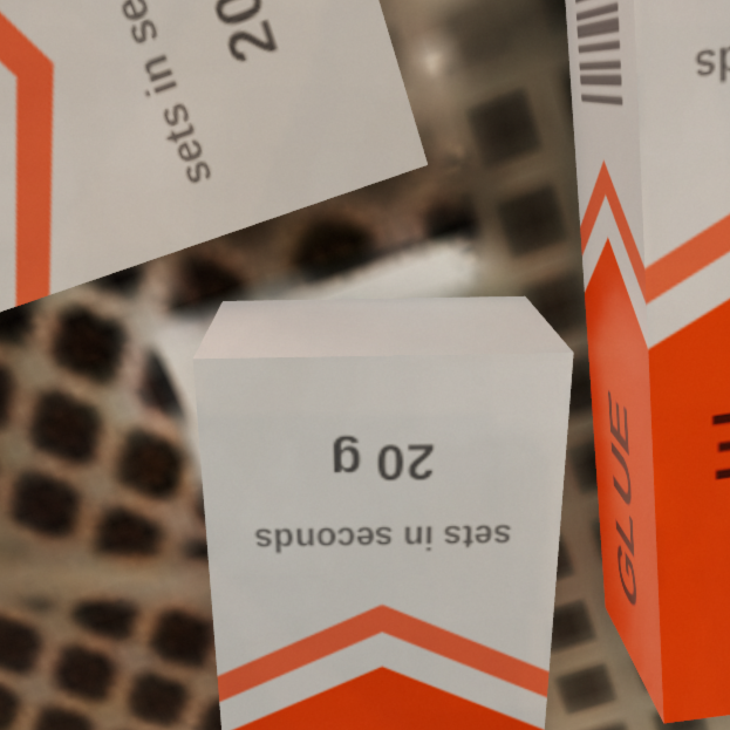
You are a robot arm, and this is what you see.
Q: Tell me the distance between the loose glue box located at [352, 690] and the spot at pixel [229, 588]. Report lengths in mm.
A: 19 mm
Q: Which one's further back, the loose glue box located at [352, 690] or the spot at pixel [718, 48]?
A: the loose glue box located at [352, 690]
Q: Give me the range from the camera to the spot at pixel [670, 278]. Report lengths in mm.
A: 82 mm
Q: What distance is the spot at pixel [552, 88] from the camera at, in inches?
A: 3.9 in
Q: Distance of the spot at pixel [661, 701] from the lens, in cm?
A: 9.9 cm
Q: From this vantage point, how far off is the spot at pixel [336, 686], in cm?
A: 9.6 cm
